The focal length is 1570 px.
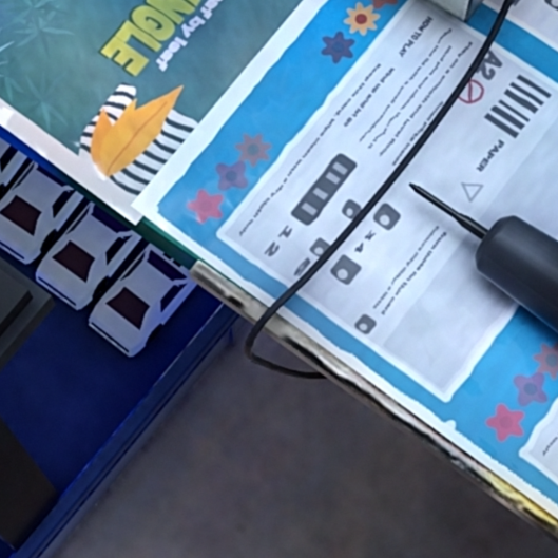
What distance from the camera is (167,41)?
638 millimetres

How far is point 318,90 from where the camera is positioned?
0.630 meters

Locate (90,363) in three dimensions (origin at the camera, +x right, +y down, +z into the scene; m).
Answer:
(-0.161, 0.072, 1.339)

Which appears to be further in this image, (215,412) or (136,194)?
(215,412)

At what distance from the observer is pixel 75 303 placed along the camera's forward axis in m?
1.334

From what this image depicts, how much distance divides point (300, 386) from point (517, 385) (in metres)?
0.752

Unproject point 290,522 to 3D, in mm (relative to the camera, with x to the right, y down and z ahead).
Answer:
(10, 202, 1304)

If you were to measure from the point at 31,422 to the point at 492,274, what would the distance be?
2.624 ft

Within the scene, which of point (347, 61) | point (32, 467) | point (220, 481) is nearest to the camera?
point (347, 61)

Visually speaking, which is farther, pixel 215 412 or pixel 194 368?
pixel 215 412

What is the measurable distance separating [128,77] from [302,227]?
0.096 m

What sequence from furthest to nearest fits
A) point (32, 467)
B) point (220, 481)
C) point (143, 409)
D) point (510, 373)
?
point (220, 481), point (143, 409), point (32, 467), point (510, 373)

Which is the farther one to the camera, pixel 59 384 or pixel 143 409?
pixel 59 384

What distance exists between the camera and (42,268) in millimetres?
1336

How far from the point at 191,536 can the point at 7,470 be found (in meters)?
0.299

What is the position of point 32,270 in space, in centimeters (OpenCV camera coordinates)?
(-21.5, -0.7, 136.4)

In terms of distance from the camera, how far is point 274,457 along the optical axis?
4.334 ft

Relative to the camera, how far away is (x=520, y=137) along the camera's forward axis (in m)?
0.623

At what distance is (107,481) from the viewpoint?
1278 mm

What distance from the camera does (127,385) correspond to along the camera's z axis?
1332mm

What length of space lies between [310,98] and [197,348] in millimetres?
610

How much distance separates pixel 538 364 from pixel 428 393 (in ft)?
0.141

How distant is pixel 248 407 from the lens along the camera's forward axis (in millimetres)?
1334
